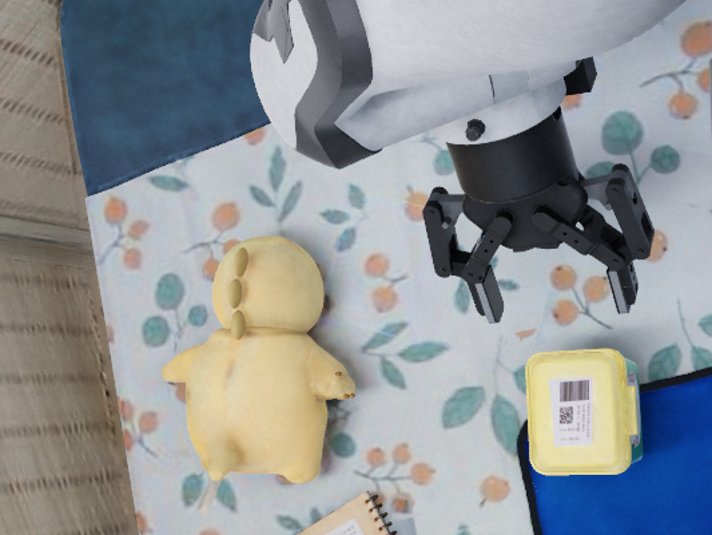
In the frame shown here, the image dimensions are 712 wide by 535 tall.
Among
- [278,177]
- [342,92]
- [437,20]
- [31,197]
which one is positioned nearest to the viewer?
[437,20]

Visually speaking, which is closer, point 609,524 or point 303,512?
point 609,524

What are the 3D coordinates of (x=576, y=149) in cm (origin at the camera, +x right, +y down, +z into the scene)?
(17.4, -9.3, 99.2)

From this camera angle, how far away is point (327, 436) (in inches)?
42.10

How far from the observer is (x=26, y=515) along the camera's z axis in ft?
4.235

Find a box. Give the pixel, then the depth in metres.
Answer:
[584, 421], 0.892 metres

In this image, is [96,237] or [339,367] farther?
[96,237]

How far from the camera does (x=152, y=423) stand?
3.779 ft

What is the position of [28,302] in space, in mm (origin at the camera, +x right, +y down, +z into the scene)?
(-385, 42, 1471)

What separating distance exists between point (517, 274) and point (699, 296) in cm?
14.4

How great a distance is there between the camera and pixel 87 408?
1464mm

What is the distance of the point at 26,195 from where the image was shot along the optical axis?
57.47 inches

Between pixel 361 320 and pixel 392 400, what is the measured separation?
0.241 ft

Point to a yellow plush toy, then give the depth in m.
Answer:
[238,388], 0.991 m

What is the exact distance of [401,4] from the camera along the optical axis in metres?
0.434

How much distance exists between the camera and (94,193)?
3.961ft

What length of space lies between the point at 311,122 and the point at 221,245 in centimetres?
55.1

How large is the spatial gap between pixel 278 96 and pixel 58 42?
744mm

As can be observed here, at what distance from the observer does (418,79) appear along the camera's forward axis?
1.552ft
